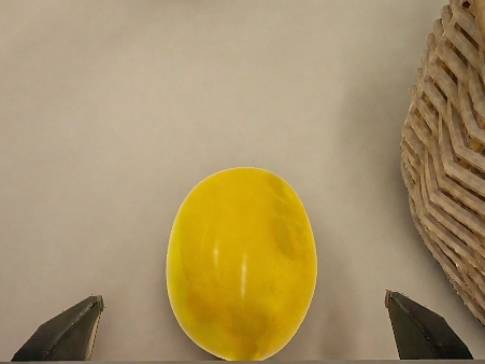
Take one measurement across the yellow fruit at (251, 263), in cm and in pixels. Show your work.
Real size: about 4.9 cm
Opposite edges: (166, 263), (316, 263)
Size in pixels = 316 - 166 = 150 px
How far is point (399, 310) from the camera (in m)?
0.107
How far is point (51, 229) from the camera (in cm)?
18.7
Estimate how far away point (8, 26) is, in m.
0.304
